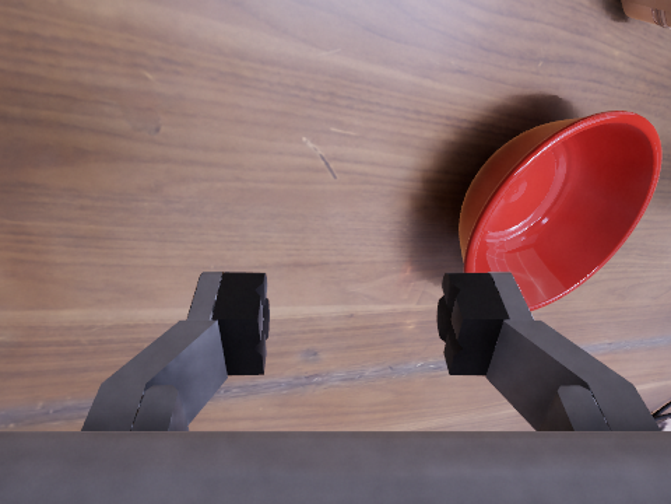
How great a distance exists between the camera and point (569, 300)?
1.726 ft

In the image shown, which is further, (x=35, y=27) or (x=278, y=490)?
(x=35, y=27)

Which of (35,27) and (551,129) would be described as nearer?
(35,27)

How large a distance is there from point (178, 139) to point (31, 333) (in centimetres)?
14.6

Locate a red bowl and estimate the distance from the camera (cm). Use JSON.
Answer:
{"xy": [569, 224], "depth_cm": 41.2}

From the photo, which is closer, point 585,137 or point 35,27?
point 35,27

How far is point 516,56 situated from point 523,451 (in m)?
0.30

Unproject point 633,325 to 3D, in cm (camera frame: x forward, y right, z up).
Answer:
(63.0, 37.0, -9.1)

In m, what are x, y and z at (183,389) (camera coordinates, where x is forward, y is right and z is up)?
(0.096, -0.030, -0.027)

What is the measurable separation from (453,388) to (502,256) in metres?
0.19

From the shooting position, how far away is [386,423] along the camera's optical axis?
518mm

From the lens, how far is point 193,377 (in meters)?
0.10

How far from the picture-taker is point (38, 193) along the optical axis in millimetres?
243

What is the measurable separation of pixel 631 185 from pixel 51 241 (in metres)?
0.39

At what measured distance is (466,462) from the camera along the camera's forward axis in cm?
6.7

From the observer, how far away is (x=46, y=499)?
2.41 inches

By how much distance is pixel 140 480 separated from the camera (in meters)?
0.06

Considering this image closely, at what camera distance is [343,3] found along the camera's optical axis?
0.25m
